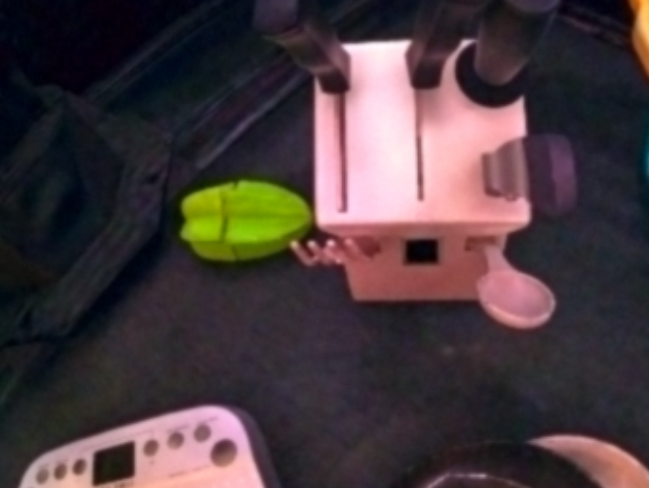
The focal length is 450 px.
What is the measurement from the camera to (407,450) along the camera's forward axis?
193mm

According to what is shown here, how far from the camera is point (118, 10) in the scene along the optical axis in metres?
0.392

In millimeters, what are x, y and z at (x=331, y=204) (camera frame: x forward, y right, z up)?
(144, 2, 13)

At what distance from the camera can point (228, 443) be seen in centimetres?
18.3

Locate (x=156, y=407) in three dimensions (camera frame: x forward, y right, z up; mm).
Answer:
(229, -96, -89)

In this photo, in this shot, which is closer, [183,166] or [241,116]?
[183,166]

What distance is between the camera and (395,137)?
0.139 metres

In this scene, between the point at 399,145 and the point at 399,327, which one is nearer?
the point at 399,145

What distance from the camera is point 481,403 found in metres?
0.198

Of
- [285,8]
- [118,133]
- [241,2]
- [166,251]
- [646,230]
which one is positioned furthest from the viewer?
[241,2]

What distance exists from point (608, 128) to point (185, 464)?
34.3 centimetres

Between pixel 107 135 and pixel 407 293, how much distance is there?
0.273 meters

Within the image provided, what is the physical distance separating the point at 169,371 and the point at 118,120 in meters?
0.221

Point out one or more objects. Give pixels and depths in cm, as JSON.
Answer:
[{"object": "green toy vegetable", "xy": [264, 213], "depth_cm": 24.8}, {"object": "toy knife", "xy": [302, 31], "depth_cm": 9.2}, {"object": "green toy star fruit", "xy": [196, 211], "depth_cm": 25.1}]

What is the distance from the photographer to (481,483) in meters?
0.142

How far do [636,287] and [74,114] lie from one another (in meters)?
0.356

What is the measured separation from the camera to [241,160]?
318mm

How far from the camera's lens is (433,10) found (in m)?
0.098
